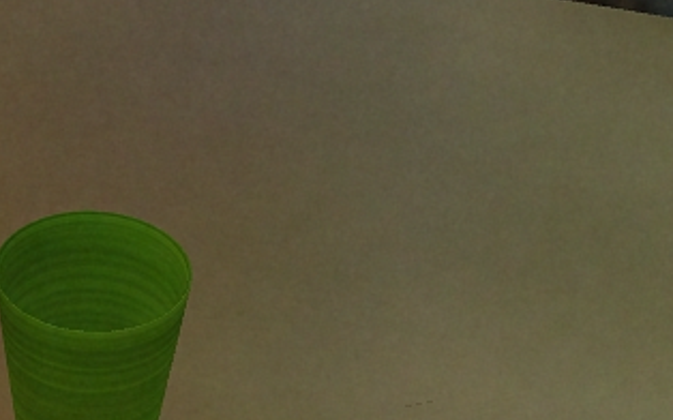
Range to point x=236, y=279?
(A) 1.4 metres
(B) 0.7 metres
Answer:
A
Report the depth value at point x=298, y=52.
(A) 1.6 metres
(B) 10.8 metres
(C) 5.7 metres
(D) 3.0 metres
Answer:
A
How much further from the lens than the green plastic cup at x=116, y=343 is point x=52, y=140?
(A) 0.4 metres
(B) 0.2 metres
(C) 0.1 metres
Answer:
B
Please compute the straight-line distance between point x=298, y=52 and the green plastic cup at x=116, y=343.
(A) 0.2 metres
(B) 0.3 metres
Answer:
B
